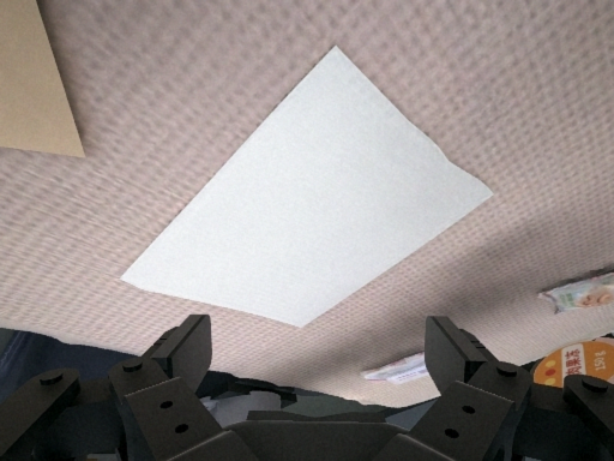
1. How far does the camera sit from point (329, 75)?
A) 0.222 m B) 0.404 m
A
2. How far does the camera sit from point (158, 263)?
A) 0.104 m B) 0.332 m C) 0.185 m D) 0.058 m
B
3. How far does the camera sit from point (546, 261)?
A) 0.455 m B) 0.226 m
A
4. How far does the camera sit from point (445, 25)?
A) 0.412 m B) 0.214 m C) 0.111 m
B
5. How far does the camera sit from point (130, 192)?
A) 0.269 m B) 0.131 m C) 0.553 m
A
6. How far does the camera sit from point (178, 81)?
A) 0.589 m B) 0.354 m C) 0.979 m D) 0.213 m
D
